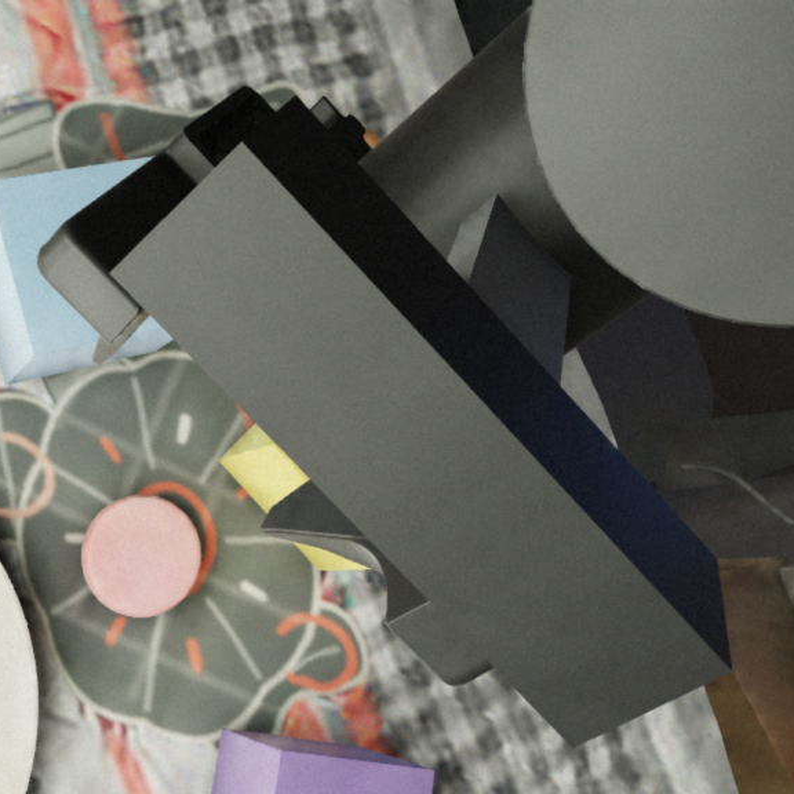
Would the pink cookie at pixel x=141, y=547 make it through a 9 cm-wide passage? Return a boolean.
True

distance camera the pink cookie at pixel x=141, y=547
41.3 cm.

